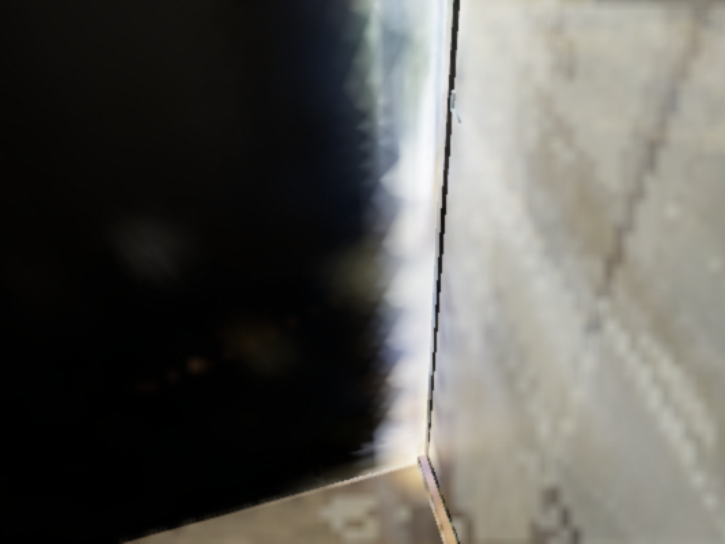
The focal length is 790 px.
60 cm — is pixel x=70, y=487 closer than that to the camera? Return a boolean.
false
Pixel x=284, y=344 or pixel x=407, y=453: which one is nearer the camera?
pixel x=284, y=344
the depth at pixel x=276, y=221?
86.4 cm
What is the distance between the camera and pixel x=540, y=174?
60.5 cm
